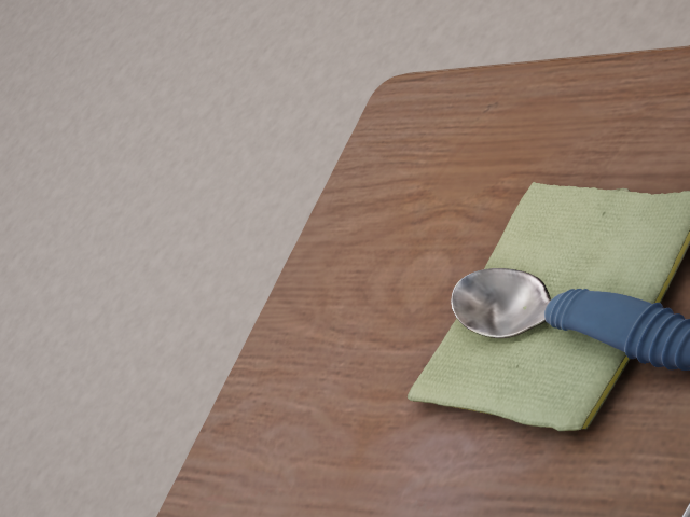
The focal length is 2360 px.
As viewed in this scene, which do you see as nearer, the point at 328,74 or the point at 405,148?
the point at 405,148

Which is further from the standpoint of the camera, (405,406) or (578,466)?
(405,406)

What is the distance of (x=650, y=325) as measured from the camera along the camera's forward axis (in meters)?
0.878

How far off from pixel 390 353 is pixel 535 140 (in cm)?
11.4

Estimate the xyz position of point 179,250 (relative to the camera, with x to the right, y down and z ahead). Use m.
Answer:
(-0.171, -0.008, 2.438)

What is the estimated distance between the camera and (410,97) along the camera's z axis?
43.80 inches

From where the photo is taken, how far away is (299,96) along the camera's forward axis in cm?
246.3

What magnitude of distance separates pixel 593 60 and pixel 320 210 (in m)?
0.154

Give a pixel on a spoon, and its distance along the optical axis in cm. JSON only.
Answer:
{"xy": [647, 326], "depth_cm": 87.7}

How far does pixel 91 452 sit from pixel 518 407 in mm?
1446

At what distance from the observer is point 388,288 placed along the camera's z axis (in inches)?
40.70

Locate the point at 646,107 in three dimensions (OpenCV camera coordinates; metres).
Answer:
(0.126, -0.063, 0.989)

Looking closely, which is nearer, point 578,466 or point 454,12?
point 578,466

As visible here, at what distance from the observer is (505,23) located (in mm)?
2289

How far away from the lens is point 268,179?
94.70 inches

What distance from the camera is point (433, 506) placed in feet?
3.044

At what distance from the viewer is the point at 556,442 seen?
0.903 metres
